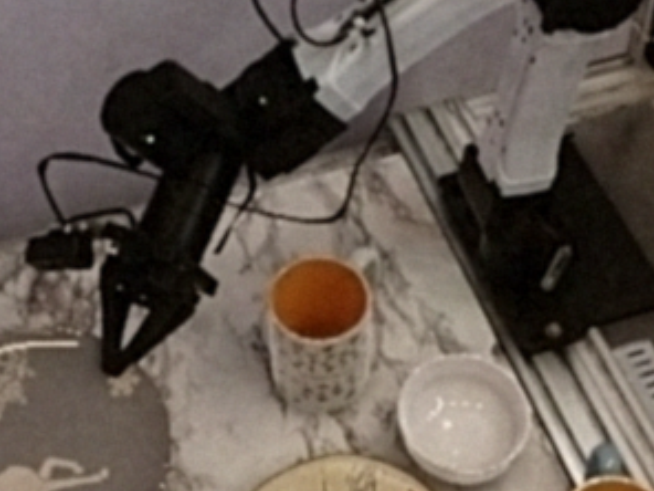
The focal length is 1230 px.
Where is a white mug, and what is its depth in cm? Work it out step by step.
Position in the image: (314, 368)
Endpoints: (323, 257), (323, 411)
Apparent size = 411 - 257 = 154 px
Actual size: about 13.8 cm
Distance = focal length * actual size / apparent size = 1230 * 13.8 / 154 = 110.2 cm
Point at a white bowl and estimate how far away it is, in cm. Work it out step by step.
Position in the image: (489, 410)
Endpoints: (415, 369), (510, 464)
Apparent size = sqrt((510 - 415)^2 + (464 - 369)^2) = 134 px
Actual size: about 11.3 cm
Distance = focal length * actual size / apparent size = 1230 * 11.3 / 134 = 103.7 cm
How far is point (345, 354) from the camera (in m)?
1.033
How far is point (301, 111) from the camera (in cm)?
91.9
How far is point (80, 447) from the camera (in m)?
0.889
